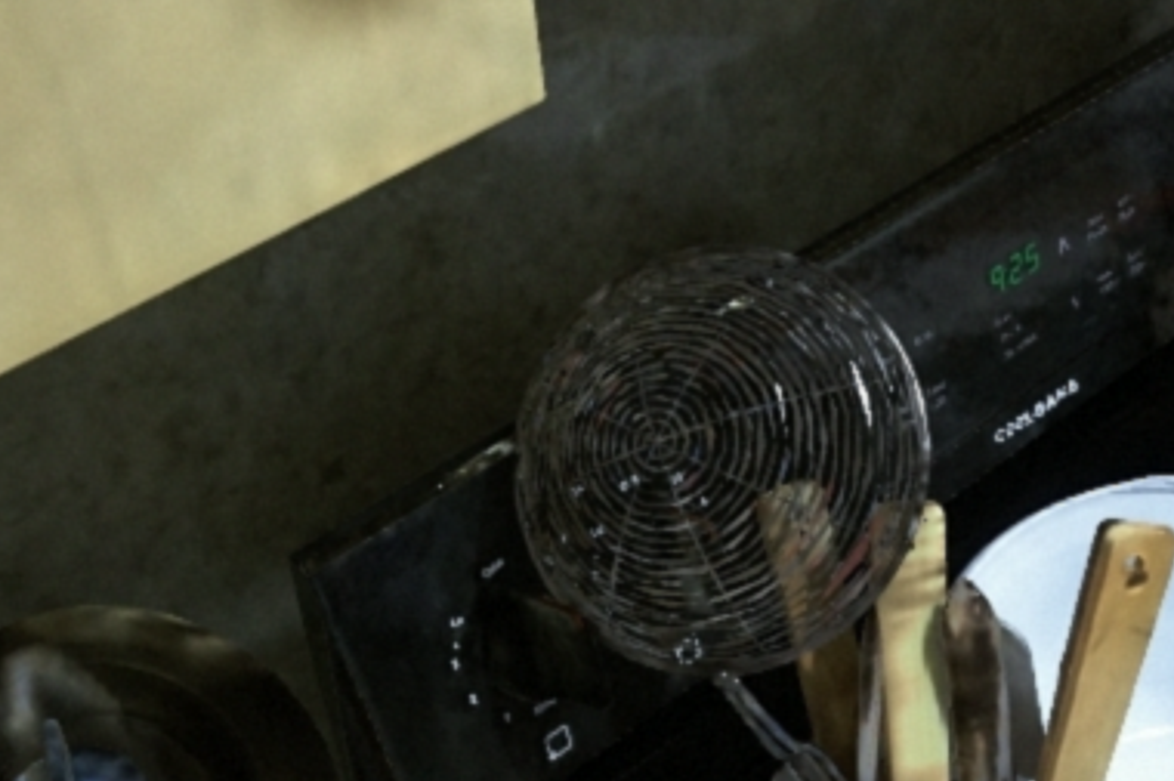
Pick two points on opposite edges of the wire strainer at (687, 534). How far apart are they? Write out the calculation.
Physical size ≈ 14.3 cm
Edges: (516, 501), (895, 575)
Apparent size = √((895 - 516)² + (575 - 501)²) = 386 px
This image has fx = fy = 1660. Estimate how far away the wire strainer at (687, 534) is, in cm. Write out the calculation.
Distance from the camera = focal length × physical size / apparent size = 1660 × 14.3 / 386 = 61.5 cm
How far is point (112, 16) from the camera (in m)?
0.27
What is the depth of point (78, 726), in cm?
58.3
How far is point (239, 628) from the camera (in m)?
0.73
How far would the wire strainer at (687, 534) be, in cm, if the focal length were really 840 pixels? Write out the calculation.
Distance from the camera = focal length × physical size / apparent size = 840 × 14.3 / 386 = 31.1 cm
